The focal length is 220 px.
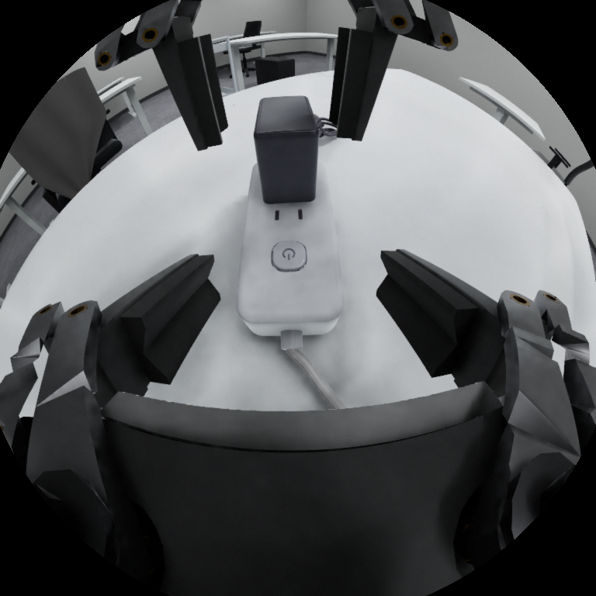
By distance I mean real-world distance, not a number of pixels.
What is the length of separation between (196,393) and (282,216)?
0.113 m

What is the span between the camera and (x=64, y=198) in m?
0.564

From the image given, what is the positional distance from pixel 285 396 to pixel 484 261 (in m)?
0.193

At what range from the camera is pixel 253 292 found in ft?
0.332

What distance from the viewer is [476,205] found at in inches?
6.66

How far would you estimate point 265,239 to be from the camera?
111mm

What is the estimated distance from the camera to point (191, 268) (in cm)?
7.4

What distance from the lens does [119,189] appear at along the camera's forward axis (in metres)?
0.181

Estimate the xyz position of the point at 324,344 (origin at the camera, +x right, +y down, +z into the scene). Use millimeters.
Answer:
(15, 26, 124)

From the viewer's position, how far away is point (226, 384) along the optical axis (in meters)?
0.116

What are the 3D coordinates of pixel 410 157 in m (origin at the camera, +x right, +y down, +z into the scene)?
(0.124, -0.153, 0.189)

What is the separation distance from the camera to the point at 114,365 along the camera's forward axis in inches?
1.50

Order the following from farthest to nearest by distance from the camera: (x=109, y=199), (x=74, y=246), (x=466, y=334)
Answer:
(x=109, y=199) > (x=74, y=246) > (x=466, y=334)

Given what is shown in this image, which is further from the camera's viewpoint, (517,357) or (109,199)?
(109,199)

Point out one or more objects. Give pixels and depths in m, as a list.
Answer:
- power strip cord [335,400]: 0.102 m
- black power adapter [283,143]: 0.082 m
- white power strip [271,282]: 0.103 m

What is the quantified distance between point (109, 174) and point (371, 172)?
0.334 m

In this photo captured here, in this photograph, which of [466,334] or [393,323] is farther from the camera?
[393,323]

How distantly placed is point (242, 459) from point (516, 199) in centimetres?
38.7
